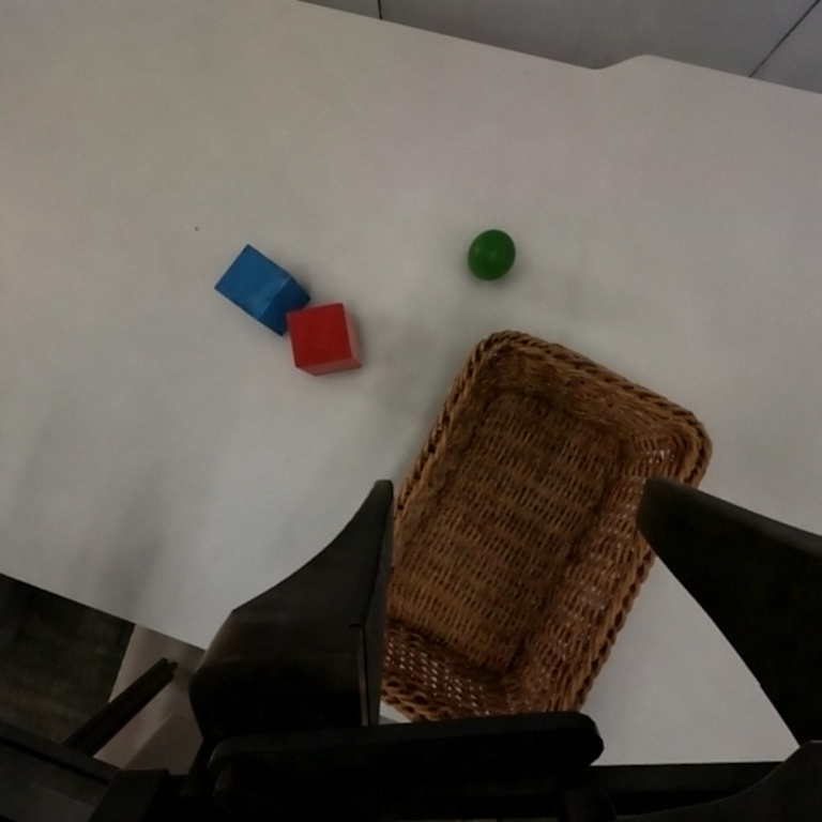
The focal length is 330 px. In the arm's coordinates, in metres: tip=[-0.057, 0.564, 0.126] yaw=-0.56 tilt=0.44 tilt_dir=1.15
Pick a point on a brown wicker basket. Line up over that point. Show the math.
Brown wicker basket: at (529, 360)
Where the gripper would land: (462, 461)
Gap right in the image ≈ 0.050 m
Gap up in the image ≈ 0.084 m
Image right, in the arm's axes = (cos(yaw), sin(yaw)) = (cos(-0.56), sin(-0.56)) = (0.847, -0.531)
Image up, in the arm's axes = (-sin(yaw), cos(yaw)) = (0.531, 0.847)
Move = gap right · image right + gap up · image up = 0.050 · (0.847, -0.531) + 0.084 · (0.531, 0.847) = (0.087, 0.045) m
New position = tip + move = (-0.057, 0.564) + (0.087, 0.045) = (0.030, 0.609) m
Distance to move = √(0.087² + 0.045²) = 0.098 m
Lined up before the move (within 0.02 m)? 0.098 ≥ 0.02, so no
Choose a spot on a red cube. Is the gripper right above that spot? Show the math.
Red cube: at (324, 341)
Where the gripper would land: (462, 461)
Gap right in the image ≈ -0.118 m
Gap up in the image ≈ 0.102 m
Image right, in the arm's axes = (cos(yaw), sin(yaw)) = (cos(-0.56), sin(-0.56)) = (0.847, -0.531)
Image up, in the arm's axes = (-sin(yaw), cos(yaw)) = (0.531, 0.847)
Move = gap right · image right + gap up · image up = -0.118 · (0.847, -0.531) + 0.102 · (0.531, 0.847) = (-0.046, 0.149) m
New position = tip + move = (-0.057, 0.564) + (-0.046, 0.149) = (-0.103, 0.713) m
Distance to move = √((-0.046)² + 0.149²) = 0.156 m
Lined up (within 0.02 m)? 0.156 ≥ 0.02, so no
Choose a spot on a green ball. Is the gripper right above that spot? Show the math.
Green ball: at (484, 256)
Where the gripper would land: (462, 461)
Gap right in the image ≈ 0.018 m
Gap up in the image ≈ 0.180 m
Image right, in the arm's axes = (cos(yaw), sin(yaw)) = (cos(-0.56), sin(-0.56)) = (0.847, -0.531)
Image up, in the arm's axes = (-sin(yaw), cos(yaw)) = (0.531, 0.847)
Move = gap right · image right + gap up · image up = 0.018 · (0.847, -0.531) + 0.180 · (0.531, 0.847) = (0.111, 0.143) m
New position = tip + move = (-0.057, 0.564) + (0.111, 0.143) = (0.054, 0.707) m
Distance to move = √(0.111² + 0.143²) = 0.181 m
Lined up (within 0.02 m)? 0.181 ≥ 0.02, so no
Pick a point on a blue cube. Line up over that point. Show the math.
Blue cube: at (274, 286)
Where the gripper would land: (462, 461)
Gap right in the image ≈ -0.163 m
Gap up in the image ≈ 0.151 m
Image right, in the arm's axes = (cos(yaw), sin(yaw)) = (cos(-0.56), sin(-0.56)) = (0.847, -0.531)
Image up, in the arm's axes = (-sin(yaw), cos(yaw)) = (0.531, 0.847)
Move = gap right · image right + gap up · image up = -0.163 · (0.847, -0.531) + 0.151 · (0.531, 0.847) = (-0.058, 0.214) m
New position = tip + move = (-0.057, 0.564) + (-0.058, 0.214) = (-0.115, 0.778) m
Distance to move = √((-0.058)² + 0.214²) = 0.222 m
Lined up before the move (within 0.02 m)? 0.222 ≥ 0.02, so no
